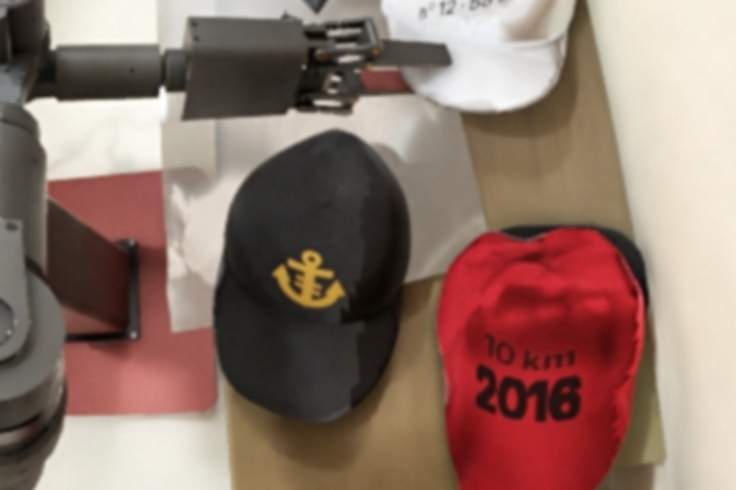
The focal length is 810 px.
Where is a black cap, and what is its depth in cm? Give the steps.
Location: (279, 260)
Opposite edges: (291, 417), (333, 128)
Size in pixels = √((333 − 291)² + (417 − 128)²) = 292 px
True size ≈ 23.8 cm
Distance = focal length × true size ÷ size in pixels = 810 × 23.8 ÷ 292 = 66.0 cm
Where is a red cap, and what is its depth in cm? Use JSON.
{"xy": [528, 363], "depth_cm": 61.7}
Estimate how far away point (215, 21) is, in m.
0.615
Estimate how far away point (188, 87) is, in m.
0.624
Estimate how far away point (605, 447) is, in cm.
60.1
